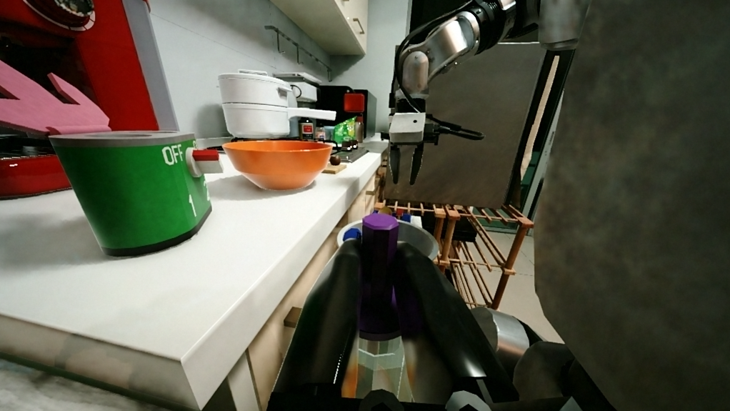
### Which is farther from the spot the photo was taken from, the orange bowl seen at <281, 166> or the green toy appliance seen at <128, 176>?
The farther one is the orange bowl.

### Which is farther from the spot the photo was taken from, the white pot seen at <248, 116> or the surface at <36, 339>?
The farther one is the white pot seen at <248, 116>.

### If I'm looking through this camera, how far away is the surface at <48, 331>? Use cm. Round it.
It's 10 centimeters away.

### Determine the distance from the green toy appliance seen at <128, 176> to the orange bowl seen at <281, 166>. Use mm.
Roughly 146 millimeters.

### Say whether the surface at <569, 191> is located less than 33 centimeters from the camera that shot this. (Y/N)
Y

